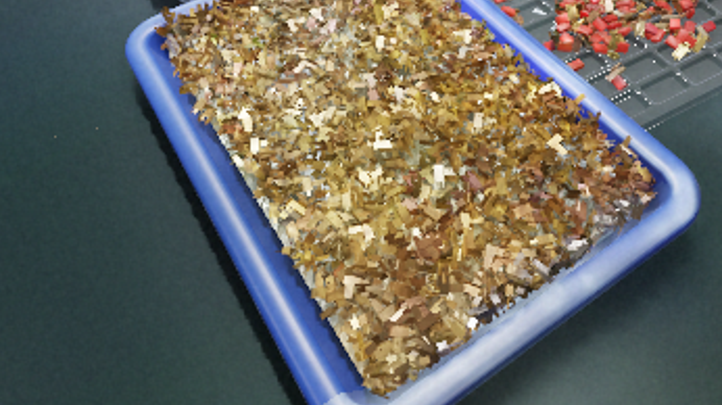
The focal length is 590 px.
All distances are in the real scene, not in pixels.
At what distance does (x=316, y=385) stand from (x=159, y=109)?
22.9cm

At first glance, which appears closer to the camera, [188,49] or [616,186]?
[616,186]

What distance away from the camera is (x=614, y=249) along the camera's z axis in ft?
1.07

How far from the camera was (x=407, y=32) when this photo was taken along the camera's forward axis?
0.44 m

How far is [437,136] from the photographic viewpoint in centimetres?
39.1

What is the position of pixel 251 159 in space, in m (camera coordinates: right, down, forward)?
(-0.070, -0.029, 0.404)

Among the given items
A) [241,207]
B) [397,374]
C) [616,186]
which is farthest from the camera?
[241,207]

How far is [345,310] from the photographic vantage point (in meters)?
0.33

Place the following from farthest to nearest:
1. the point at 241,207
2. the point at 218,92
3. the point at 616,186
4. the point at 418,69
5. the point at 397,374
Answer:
the point at 218,92, the point at 418,69, the point at 241,207, the point at 616,186, the point at 397,374

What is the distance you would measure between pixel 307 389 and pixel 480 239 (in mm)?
126

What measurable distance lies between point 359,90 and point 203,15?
15.6cm

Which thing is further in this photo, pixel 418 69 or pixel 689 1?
pixel 689 1

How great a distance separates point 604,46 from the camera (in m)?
0.45

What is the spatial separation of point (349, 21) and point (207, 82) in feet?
0.37

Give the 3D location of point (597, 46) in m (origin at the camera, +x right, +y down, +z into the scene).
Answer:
(0.191, -0.124, 0.444)

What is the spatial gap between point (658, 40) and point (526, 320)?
0.28 m

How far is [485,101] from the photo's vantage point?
0.38 meters

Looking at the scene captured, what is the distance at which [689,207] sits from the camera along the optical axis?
33.2 centimetres

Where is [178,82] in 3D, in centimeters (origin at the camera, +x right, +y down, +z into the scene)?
(-13.6, -9.3, 46.8)

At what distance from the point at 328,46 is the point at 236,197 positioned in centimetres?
13.7

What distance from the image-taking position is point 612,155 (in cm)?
36.5

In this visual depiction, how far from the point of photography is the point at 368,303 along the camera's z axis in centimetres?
33.6

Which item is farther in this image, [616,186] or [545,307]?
[616,186]
